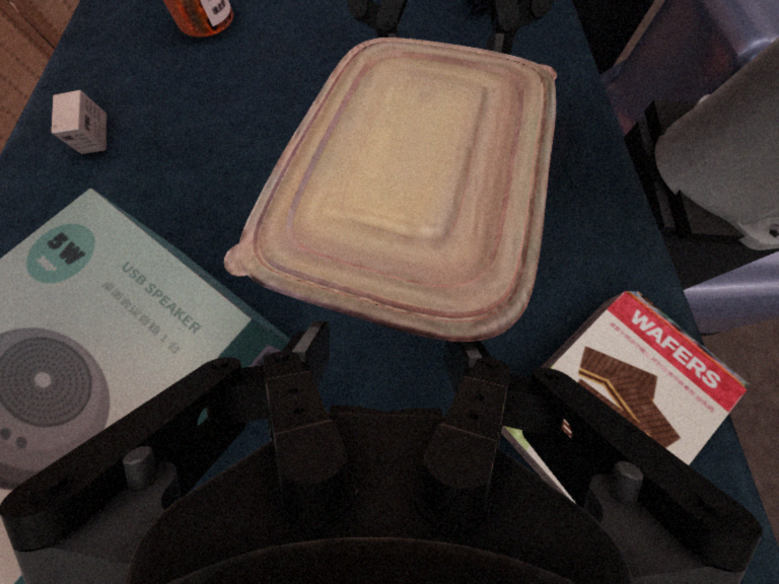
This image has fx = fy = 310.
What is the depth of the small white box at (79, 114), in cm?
33.0
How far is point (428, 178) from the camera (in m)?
0.15
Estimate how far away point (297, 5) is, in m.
0.44
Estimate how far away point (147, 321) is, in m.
0.18
